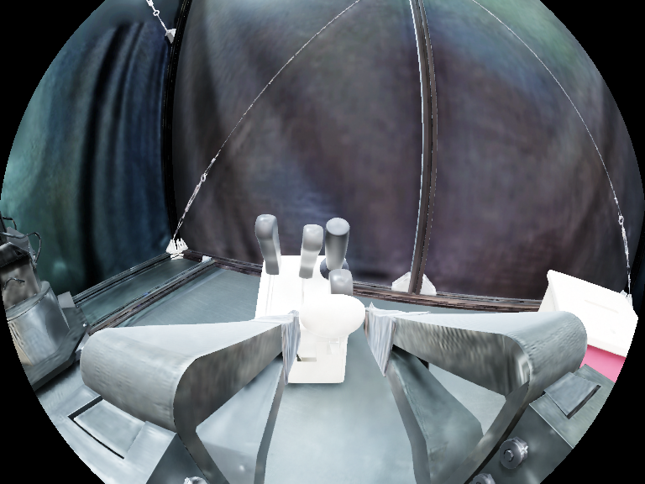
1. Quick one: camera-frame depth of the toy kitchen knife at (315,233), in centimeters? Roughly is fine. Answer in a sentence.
Along the camera's viewing axis, the toy kitchen knife at (315,233) is 13 cm out.
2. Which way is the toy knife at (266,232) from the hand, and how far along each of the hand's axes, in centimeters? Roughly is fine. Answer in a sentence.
In the tool frame, the toy knife at (266,232) is offset from the fingertips by 4 cm to the left, 3 cm up and 5 cm forward.
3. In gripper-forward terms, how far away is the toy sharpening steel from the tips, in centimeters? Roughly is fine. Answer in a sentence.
Measured along the approach axis, the fingertips are short of the toy sharpening steel by 6 cm.
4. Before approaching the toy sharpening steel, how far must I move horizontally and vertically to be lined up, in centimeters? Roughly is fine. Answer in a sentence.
Aligning the claw with the toy sharpening steel in the gripper frame takes 0 cm to the right and 2 cm up.
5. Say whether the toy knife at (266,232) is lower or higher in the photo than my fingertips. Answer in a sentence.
In the photo, the toy knife at (266,232) appears higher than the fingertips.
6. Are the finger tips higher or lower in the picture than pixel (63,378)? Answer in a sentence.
The finger tips are higher in the picture.
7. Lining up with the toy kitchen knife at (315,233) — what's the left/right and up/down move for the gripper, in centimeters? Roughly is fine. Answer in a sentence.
To line the gripper up with the toy kitchen knife at (315,233), it should move 1 cm to the left and 3 cm up.
